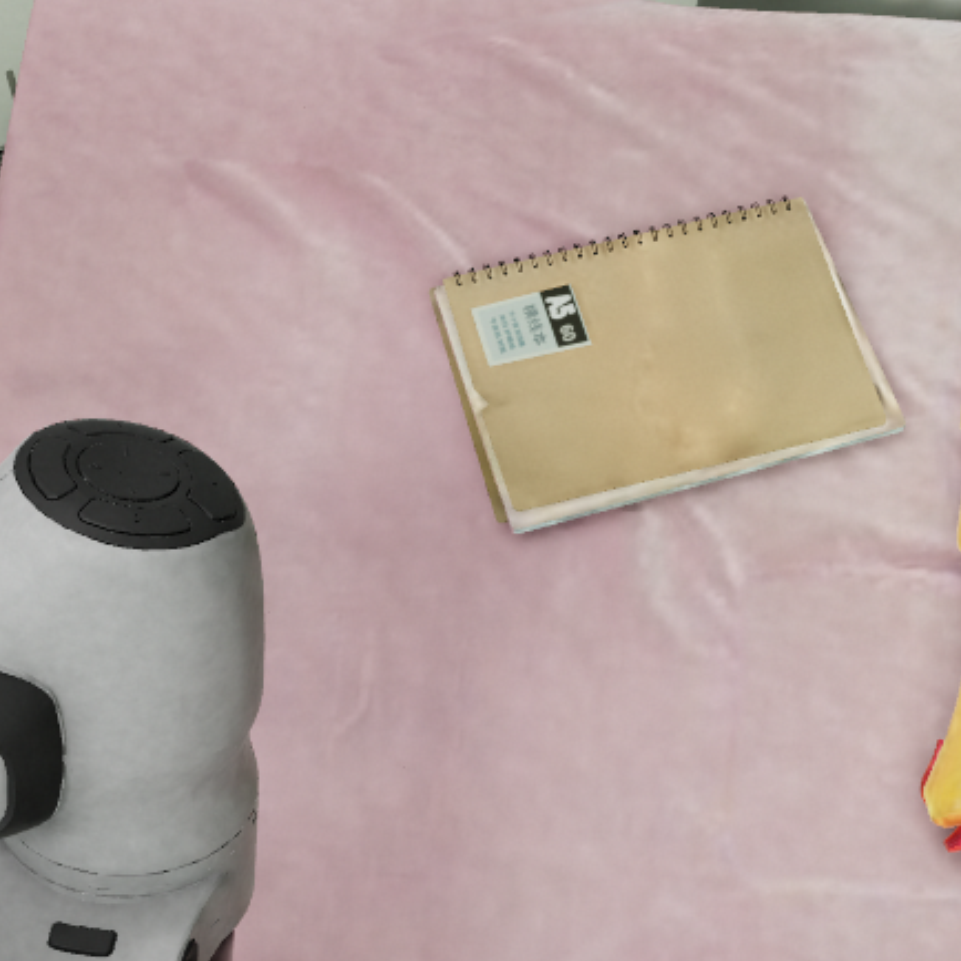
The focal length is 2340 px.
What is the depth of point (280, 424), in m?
1.235
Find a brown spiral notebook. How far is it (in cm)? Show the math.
Position in the image: (556, 439)
Endpoints: (463, 409), (852, 305)
Size in the image = √((852 − 463)² + (409 − 305)²) = 403 px
Actual size ≈ 21.9 cm
Distance from the camera = focal length × actual size / size in the image = 2340 × 21.9 / 403 = 127.2 cm
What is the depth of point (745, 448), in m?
1.224
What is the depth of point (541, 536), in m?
1.209
